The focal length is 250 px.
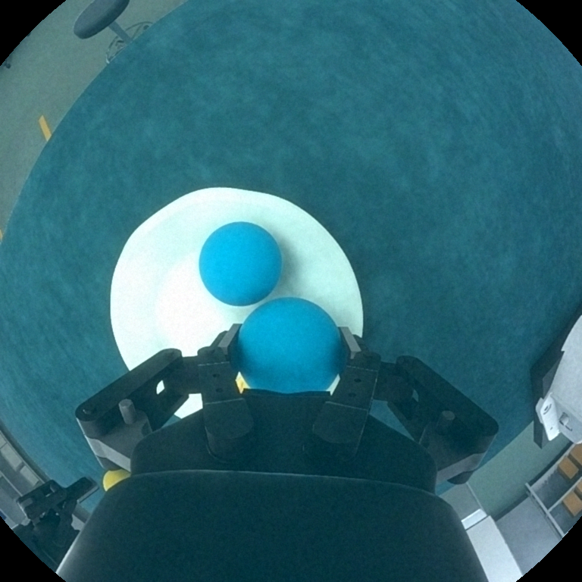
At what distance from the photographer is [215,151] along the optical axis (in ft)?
0.521

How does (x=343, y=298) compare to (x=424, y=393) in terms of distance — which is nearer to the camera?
(x=424, y=393)

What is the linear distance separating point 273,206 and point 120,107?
0.179 m

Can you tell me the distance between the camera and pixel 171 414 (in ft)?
0.304

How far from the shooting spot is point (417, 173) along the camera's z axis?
15.9 cm

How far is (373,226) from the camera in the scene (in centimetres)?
16.9

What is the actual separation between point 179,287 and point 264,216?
0.084 meters

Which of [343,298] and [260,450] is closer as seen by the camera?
[260,450]

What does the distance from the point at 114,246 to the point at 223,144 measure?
0.122m

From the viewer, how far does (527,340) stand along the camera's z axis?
188mm

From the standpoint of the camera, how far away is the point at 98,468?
24.8cm

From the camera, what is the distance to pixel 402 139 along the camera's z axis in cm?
15.4

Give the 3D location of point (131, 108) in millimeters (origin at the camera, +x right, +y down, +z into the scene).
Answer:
(-138, -157, 148)

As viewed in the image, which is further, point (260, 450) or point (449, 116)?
point (449, 116)

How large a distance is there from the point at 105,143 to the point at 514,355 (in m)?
0.451

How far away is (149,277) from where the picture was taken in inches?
6.79

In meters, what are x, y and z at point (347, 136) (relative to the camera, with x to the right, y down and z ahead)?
(0.040, -0.110, 0.155)
